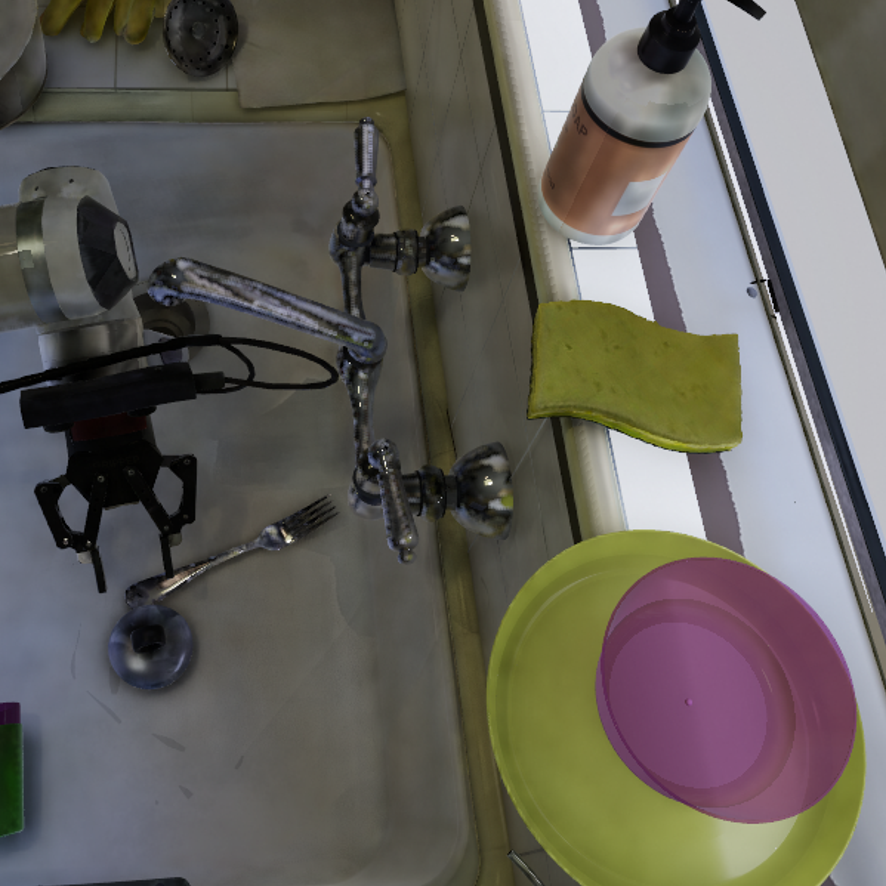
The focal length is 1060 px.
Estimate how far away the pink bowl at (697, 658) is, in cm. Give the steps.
Physical span ≈ 11.6 cm
Edge pixels: (678, 801), (778, 580)
Span in the image = √((778 − 678)² + (801 − 580)²) = 243 px
Distance from the camera = focal length × physical span / span in the image = 1060 × 11.6 / 243 = 50.6 cm
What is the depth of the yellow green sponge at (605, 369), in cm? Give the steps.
Physical span ≈ 11.9 cm
Edge pixels: (531, 353), (740, 399)
Span in the image = √((740 − 531)² + (399 − 353)²) = 214 px
Distance from the camera = focal length × physical span / span in the image = 1060 × 11.9 / 214 = 58.9 cm
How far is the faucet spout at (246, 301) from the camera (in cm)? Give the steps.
Physical span ≈ 16.8 cm
Edge pixels: (151, 274), (387, 342)
Span in the image = √((387 − 151)² + (342 − 274)²) = 246 px
Distance from the camera = focal length × physical span / span in the image = 1060 × 16.8 / 246 = 72.4 cm
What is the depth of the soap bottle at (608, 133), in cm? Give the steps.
Physical span ≈ 6.5 cm
Edge pixels: (567, 115), (674, 162)
Span in the image = √((674 − 567)² + (162 − 115)²) = 117 px
Distance from the camera = focal length × physical span / span in the image = 1060 × 6.5 / 117 = 58.9 cm
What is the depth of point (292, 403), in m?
1.09
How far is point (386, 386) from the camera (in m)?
0.99
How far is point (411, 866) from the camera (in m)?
0.80
